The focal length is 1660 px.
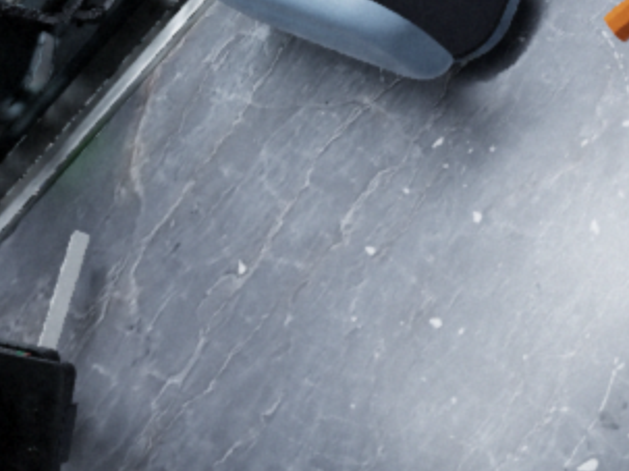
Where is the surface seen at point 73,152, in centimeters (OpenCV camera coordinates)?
(-13.6, -4.7, 93.7)

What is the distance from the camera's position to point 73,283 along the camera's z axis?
87.1cm

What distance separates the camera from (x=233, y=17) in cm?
88.9

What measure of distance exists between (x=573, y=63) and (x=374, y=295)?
0.140 metres

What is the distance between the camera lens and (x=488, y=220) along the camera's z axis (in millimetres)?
735

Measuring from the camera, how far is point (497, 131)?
74.9 centimetres

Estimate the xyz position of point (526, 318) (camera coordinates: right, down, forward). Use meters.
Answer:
(0.090, 0.035, 0.706)

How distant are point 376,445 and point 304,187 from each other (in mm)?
145

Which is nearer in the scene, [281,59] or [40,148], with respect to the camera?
[281,59]

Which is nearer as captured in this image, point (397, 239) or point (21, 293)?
point (397, 239)

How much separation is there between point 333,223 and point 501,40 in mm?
119

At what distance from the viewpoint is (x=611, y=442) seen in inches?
26.00

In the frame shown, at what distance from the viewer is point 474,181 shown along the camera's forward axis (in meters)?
0.748

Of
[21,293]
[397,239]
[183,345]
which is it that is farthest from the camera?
[21,293]

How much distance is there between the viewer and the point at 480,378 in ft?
2.331

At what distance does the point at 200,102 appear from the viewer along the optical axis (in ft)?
2.898

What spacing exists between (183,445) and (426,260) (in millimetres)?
156
